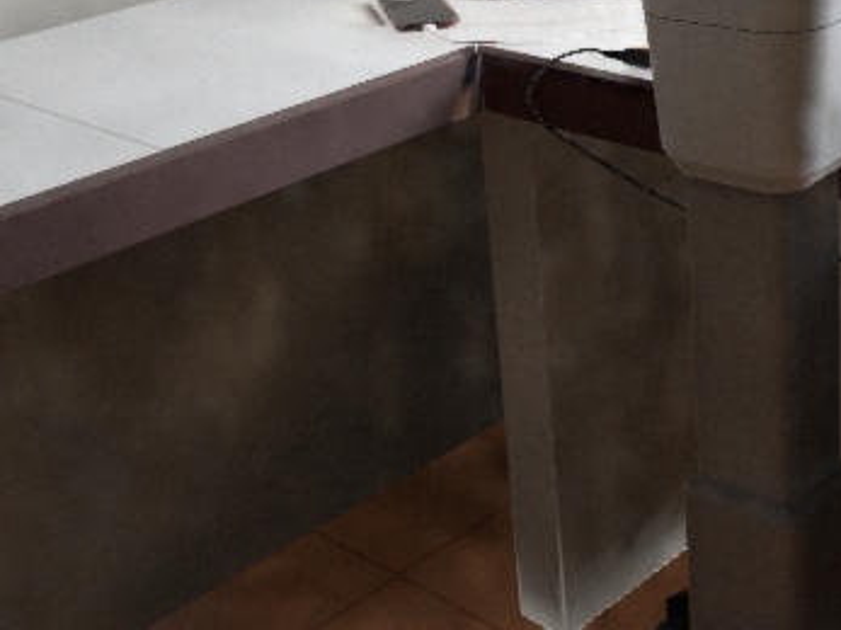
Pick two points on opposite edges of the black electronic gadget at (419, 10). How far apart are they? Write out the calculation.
Physical size ≈ 8.2 cm
Edges: (385, 14), (453, 8)
Size in pixels = √((453 - 385)² + (14 - 8)²) = 68 px
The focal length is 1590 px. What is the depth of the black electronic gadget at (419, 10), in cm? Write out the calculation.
Depth = focal length × physical size / size in pixels = 1590 × 8.2 / 68 = 191.7 cm
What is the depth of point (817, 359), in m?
1.37
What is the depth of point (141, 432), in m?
2.21
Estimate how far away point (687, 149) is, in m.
1.29
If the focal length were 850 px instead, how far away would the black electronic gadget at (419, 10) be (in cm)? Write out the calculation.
Depth = focal length × physical size / size in pixels = 850 × 8.2 / 68 = 102.5 cm
